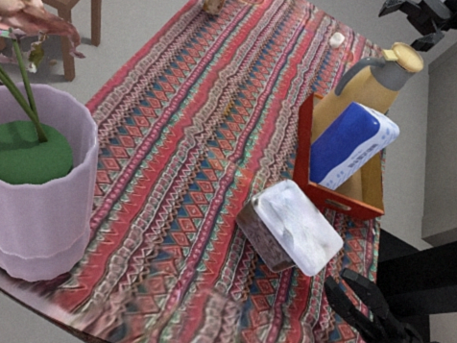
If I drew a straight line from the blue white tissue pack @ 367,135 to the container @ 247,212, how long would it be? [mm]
276 mm
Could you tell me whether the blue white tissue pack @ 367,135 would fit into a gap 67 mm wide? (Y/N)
N
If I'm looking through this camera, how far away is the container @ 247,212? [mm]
611 mm
